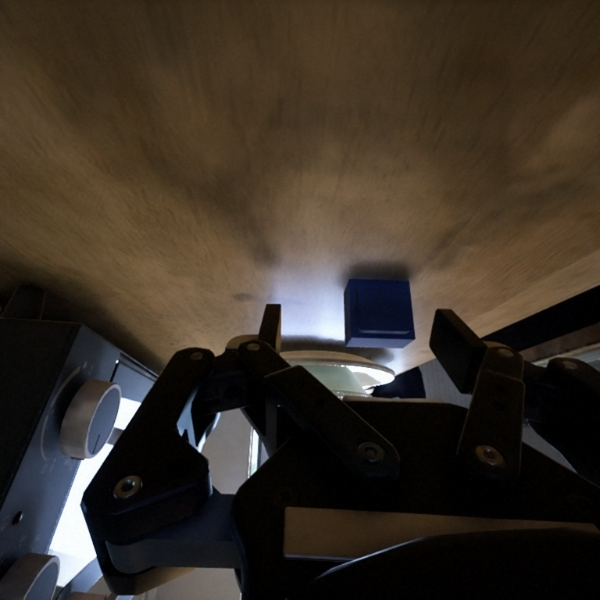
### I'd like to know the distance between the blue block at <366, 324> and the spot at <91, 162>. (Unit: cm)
It's about 12.3 centimeters.

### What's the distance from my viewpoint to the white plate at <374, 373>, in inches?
14.5 inches.

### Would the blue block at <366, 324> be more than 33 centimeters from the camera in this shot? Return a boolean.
false

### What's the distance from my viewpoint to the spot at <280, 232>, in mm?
The camera is 135 millimeters from the spot at <280, 232>.

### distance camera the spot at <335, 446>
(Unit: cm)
That's 7.2 centimeters.

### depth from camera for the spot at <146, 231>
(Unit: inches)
I'd estimate 5.4 inches.

